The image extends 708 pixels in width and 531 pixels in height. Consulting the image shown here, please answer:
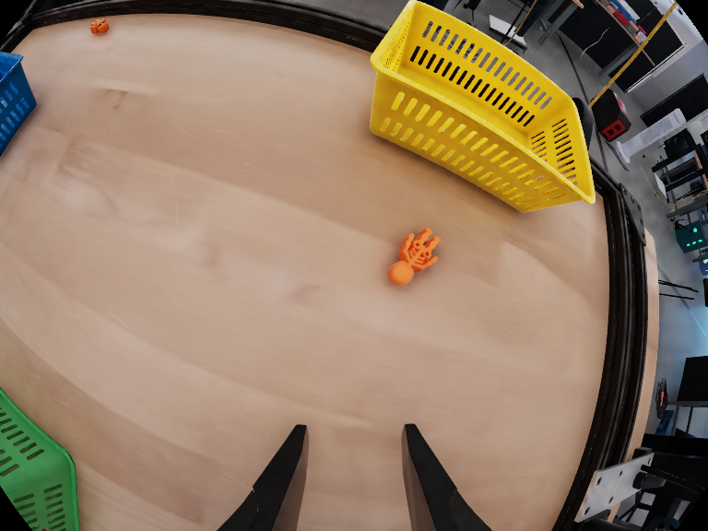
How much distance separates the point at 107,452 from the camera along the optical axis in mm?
92

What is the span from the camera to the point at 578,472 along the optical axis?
149 mm

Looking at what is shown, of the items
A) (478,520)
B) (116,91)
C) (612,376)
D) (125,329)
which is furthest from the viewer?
(612,376)

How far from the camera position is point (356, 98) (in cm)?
17.6

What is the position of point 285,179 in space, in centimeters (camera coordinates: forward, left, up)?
(15.0, 3.8, 4.7)

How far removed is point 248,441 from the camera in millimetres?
116

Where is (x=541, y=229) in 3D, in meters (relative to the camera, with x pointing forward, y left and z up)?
(0.189, -0.146, 0.028)

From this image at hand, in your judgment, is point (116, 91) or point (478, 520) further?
point (116, 91)

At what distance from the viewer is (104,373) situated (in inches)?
4.08

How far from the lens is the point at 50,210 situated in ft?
0.36

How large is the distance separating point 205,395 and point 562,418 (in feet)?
0.80

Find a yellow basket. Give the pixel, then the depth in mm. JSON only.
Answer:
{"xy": [442, 111], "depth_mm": 122}

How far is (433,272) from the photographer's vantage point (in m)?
0.16

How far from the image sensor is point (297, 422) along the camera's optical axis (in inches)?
4.87

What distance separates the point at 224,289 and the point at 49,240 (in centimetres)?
13.4

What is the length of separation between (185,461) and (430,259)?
0.553 feet

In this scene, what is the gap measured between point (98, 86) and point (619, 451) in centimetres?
56.7

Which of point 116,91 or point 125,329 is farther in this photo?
point 116,91
